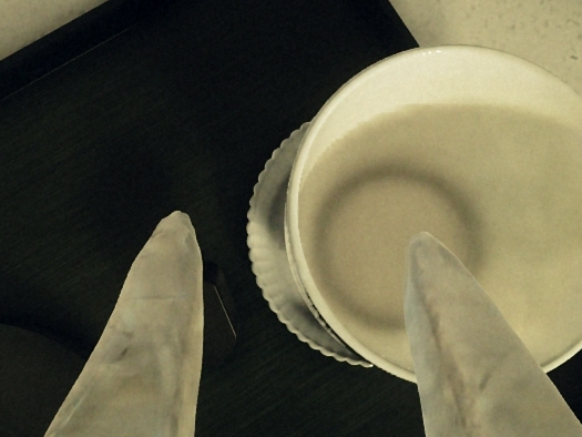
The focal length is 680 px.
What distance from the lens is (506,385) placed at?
9.1 centimetres

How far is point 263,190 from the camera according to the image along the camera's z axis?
0.263 meters

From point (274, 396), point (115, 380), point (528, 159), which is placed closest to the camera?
point (115, 380)

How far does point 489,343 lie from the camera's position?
99 millimetres

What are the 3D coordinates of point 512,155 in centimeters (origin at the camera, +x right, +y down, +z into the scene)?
(7.4, -2.1, 22.7)

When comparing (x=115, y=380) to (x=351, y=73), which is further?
(x=351, y=73)

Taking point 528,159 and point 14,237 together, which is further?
point 14,237

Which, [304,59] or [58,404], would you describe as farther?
[304,59]

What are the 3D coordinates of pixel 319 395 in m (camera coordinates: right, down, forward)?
(0.011, 0.069, 0.265)

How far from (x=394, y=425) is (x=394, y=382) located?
0.016 meters

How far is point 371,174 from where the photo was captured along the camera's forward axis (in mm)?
266

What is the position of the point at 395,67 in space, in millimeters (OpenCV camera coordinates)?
(28, -41, 184)

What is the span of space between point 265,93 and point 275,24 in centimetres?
3.0

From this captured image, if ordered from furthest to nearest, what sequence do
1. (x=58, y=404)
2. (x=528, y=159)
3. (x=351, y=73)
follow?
(x=351, y=73) > (x=58, y=404) > (x=528, y=159)

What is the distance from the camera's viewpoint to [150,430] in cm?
8.2

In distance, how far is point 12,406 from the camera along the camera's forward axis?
242mm

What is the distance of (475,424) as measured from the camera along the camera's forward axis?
0.281 feet

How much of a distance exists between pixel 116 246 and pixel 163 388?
0.190m

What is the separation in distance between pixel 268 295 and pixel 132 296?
14.9 cm

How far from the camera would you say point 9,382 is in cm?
24.4

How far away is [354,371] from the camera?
26.7 centimetres

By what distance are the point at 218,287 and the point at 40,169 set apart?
0.098 meters

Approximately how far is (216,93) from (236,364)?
0.361 ft
